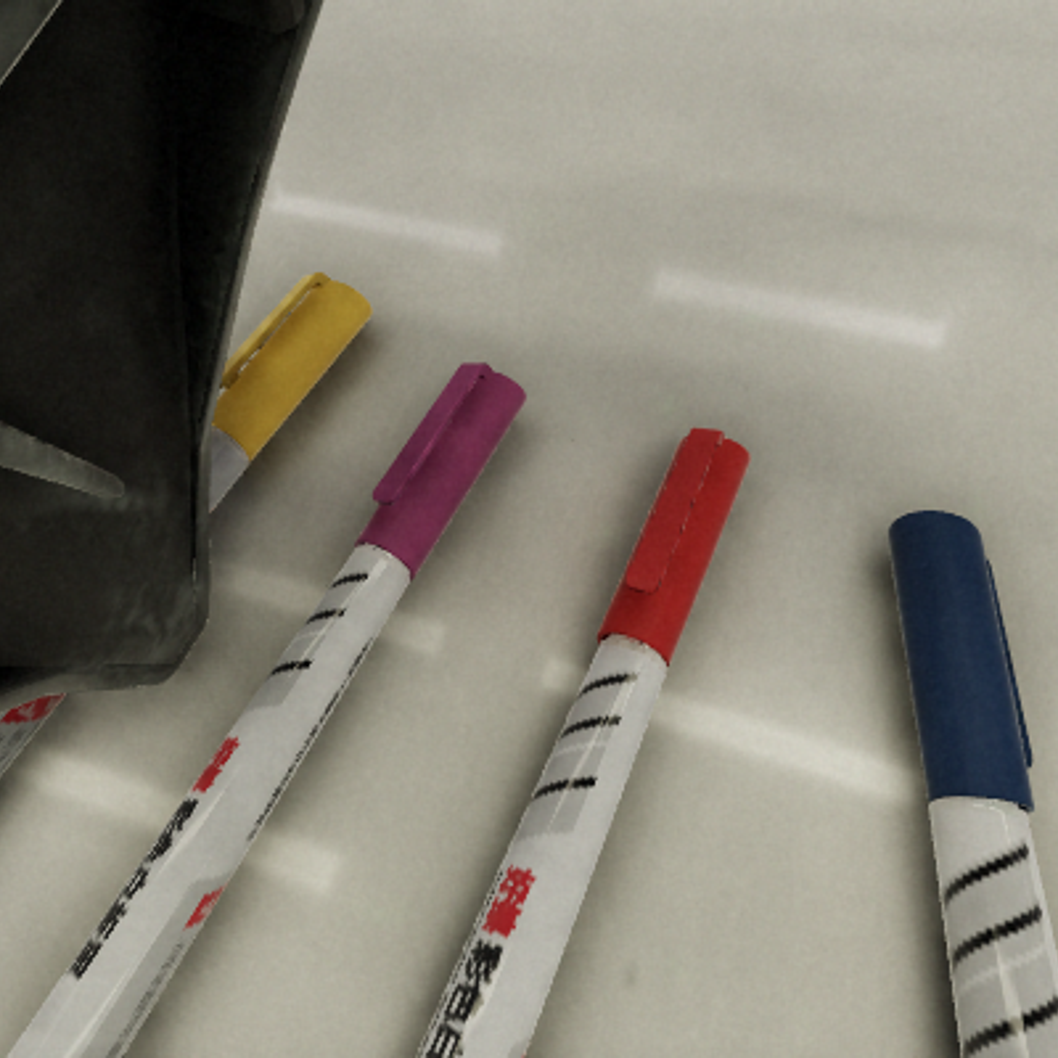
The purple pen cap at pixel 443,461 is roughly 1.3 centimetres across.
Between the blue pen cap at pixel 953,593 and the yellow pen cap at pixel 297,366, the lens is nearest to the blue pen cap.
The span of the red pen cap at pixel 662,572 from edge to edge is 1.2 centimetres.
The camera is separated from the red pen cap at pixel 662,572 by 9.2 centimetres.
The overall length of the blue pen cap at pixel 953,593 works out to 4.1 centimetres.
